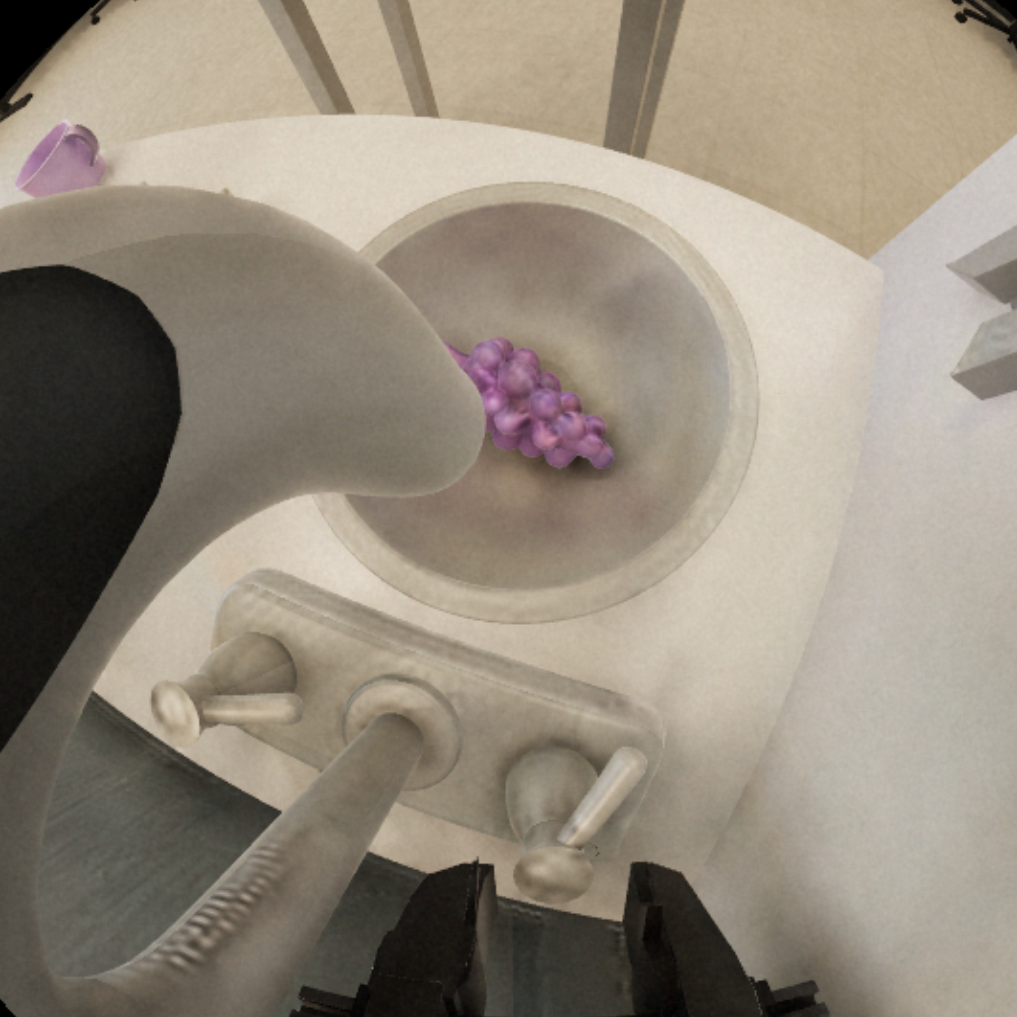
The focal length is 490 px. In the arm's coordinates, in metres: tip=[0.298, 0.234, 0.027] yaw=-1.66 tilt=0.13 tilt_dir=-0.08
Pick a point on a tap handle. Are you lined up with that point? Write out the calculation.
Tap handle: at (541, 816)
Where the gripper would land: (558, 858)
Offset right in the image ~ -0.004 m
Offset up in the image ~ 0.015 m
Image right, in the arm's axes = (cos(yaw), sin(yaw)) = (cos(-1.66), sin(-1.66)) = (-0.089, -0.996)
Image up, in the arm's axes = (-sin(yaw), cos(yaw)) = (0.996, -0.089)
Move = offset right * image right + offset up * image up = -0.004 * (-0.089, -0.996) + 0.015 * (0.996, -0.089) = (0.015, 0.003) m
Goal = tip + move = (0.298, 0.234) + (0.015, 0.003) = (0.313, 0.237) m
Length of the move = sqrt(0.015**2 + 0.003**2) = 0.015 m
Lined up (within 0.02 m)? 0.015 < 0.02, so yes
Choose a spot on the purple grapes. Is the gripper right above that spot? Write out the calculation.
Purple grapes: at (512, 389)
Where the gripper would land: (558, 858)
Offset right in the image ~ -0.015 m
Offset up in the image ~ 0.137 m
Image right, in the arm's axes = (cos(yaw), sin(yaw)) = (cos(-1.66), sin(-1.66)) = (-0.089, -0.996)
Image up, in the arm's axes = (-sin(yaw), cos(yaw)) = (0.996, -0.089)
Move = offset right * image right + offset up * image up = -0.015 * (-0.089, -0.996) + 0.137 * (0.996, -0.089) = (0.138, 0.003) m
Goal = tip + move = (0.298, 0.234) + (0.138, 0.003) = (0.436, 0.237) m
Length of the move = sqrt(0.138**2 + 0.003**2) = 0.138 m
Lined up (within 0.02 m)? 0.138 >= 0.02, so no
